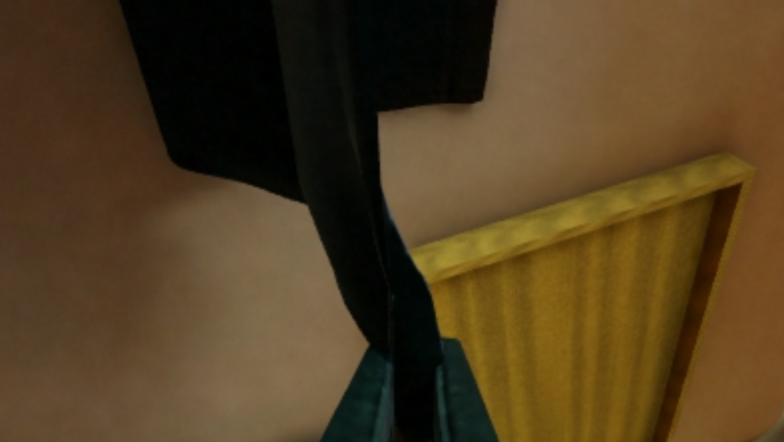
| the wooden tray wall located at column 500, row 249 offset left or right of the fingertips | right 1.9 inches |
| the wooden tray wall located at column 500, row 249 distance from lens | 11.8 inches |
